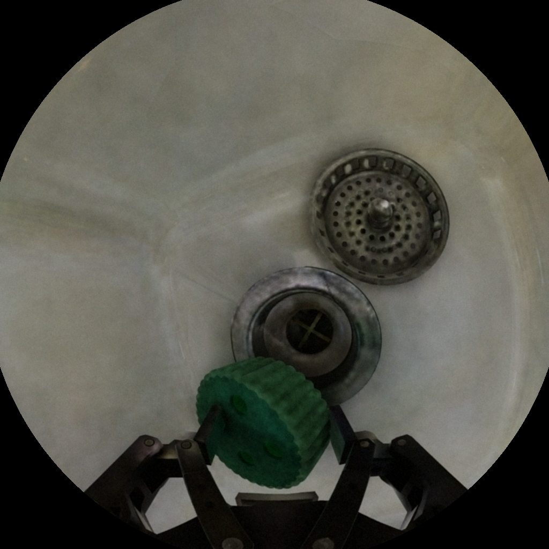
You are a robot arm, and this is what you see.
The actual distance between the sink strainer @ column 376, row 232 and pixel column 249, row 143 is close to 0.096 metres.
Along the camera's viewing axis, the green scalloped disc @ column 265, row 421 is 0.086 metres out.
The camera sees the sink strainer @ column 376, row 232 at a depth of 0.110 metres.
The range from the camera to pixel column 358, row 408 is 0.122 metres.
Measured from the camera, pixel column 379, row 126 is 0.097 metres away.
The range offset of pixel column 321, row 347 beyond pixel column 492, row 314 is 0.102 metres.
